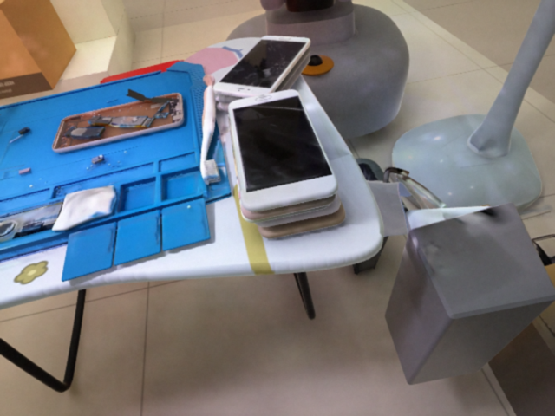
<question>what is distance of the phone screen @ x=280, y=151 to the camera</question>
<answer>11.4 inches</answer>
<question>Tell me how much more distant the surface at x=460, y=43 is than the phone logic board @ x=101, y=120.</question>
<answer>38.4 inches</answer>
<question>camera-to-brown phone housing @ x=156, y=103 minus camera-to-surface at x=25, y=278?</question>
<answer>6.4 inches</answer>
<question>How far does the phone logic board @ x=101, y=120 sit from the phone screen @ x=280, y=151?</question>
<answer>10.6 inches</answer>
<question>How far does the camera sit from the white cloth @ x=71, y=217?</question>
<answer>11.9 inches</answer>
<question>distance camera the surface at x=47, y=108</question>
<answer>19.0 inches</answer>
<question>depth of the surface at x=131, y=68 relative to the surface at x=302, y=126, how much more</question>
<answer>48.2 inches</answer>
